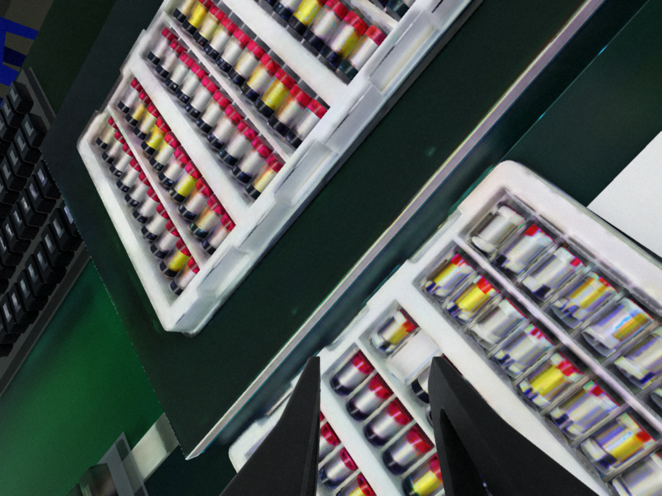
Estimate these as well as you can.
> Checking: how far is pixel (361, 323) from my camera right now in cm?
31.8
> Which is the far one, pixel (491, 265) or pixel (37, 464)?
pixel (37, 464)
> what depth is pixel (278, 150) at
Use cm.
28.9
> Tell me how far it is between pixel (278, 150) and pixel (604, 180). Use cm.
21.7
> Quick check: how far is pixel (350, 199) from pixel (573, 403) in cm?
18.6
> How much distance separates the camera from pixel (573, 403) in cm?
24.4
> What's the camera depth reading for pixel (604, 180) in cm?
26.6
